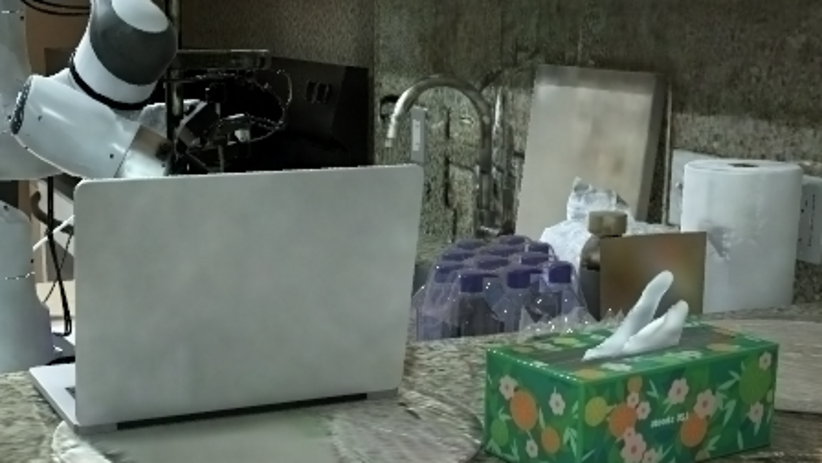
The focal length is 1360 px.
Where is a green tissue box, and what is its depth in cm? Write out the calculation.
Pixel: (624, 421)
Opposite edges: (484, 428), (775, 378)
Apparent size = √((775 − 484)² + (428 − 378)²) = 295 px
Actual size ≈ 25.4 cm
Depth = focal length × actual size ÷ apparent size = 1360 × 25.4 ÷ 295 = 117.1 cm
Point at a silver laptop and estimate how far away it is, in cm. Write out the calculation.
Pixel: (149, 267)
Opposite edges: (75, 307), (412, 291)
Apparent size = √((412 − 75)² + (307 − 291)²) = 337 px
Actual size ≈ 31.0 cm
Depth = focal length × actual size ÷ apparent size = 1360 × 31.0 ÷ 337 = 125.1 cm
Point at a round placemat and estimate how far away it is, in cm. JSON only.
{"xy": [272, 447], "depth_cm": 116.2}
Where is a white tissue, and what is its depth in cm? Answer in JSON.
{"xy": [644, 335], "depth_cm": 114.5}
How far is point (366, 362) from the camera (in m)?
1.271
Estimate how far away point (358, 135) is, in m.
3.161
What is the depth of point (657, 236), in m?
1.703
